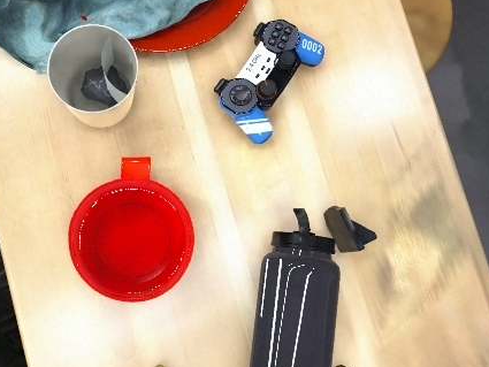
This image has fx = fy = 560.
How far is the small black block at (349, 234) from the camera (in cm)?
69.5
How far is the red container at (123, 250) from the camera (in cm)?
61.8
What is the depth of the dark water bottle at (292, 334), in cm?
61.5
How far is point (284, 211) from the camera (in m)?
0.711
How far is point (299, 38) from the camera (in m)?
0.697
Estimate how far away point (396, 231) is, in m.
0.715
